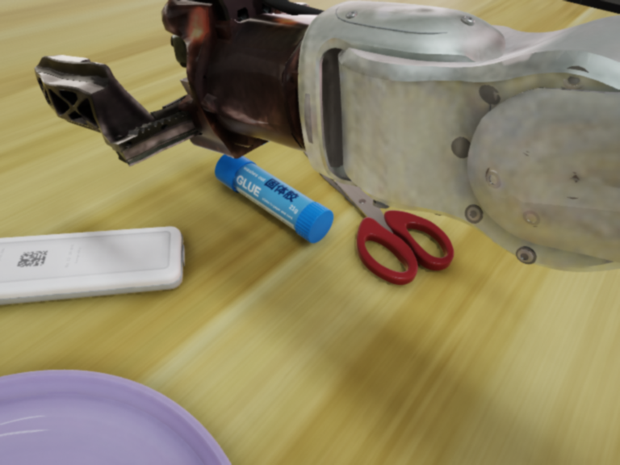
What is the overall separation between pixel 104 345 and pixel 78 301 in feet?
0.125

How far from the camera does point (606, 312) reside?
11.62 inches

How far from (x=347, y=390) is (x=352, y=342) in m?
0.030

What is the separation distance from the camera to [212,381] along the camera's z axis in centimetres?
24.1

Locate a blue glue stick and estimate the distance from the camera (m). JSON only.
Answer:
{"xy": [240, 171], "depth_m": 0.341}

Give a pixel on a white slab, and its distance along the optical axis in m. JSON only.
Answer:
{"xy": [34, 270], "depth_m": 0.271}

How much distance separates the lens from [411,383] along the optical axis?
0.816ft

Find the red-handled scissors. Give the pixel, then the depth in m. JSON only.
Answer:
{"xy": [393, 230], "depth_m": 0.330}

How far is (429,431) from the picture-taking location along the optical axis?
23.0 cm

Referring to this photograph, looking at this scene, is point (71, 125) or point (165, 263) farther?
point (71, 125)

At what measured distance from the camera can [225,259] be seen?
1.005 feet

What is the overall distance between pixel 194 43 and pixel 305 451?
184 millimetres

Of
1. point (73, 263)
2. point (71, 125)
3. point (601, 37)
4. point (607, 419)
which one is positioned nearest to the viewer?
point (601, 37)

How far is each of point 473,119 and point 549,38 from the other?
3.5cm

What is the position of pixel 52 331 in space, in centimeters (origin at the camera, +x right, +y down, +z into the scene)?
(-14.3, 5.5, 25.7)

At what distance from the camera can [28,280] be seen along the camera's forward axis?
0.872 ft

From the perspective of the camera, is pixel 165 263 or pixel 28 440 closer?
pixel 28 440

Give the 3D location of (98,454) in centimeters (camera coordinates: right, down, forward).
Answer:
(-9.4, 9.9, 20.7)

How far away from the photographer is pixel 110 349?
0.251 m

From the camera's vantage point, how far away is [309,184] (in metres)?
0.374
